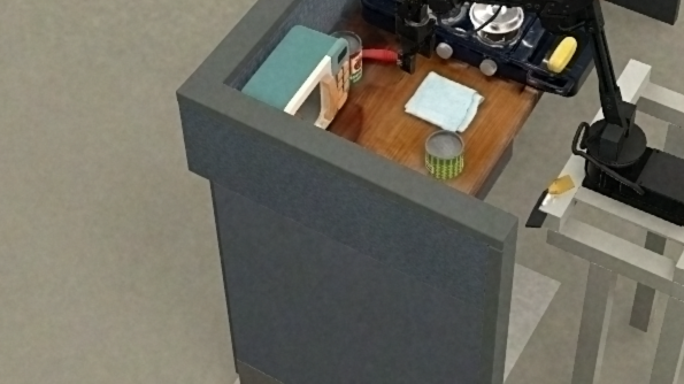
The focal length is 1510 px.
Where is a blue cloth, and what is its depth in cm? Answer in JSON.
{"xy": [430, 105], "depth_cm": 262.8}
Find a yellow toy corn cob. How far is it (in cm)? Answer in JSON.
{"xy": [566, 52], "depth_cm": 267.5}
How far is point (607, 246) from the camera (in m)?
2.479
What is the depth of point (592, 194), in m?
2.503
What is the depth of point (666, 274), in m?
2.444
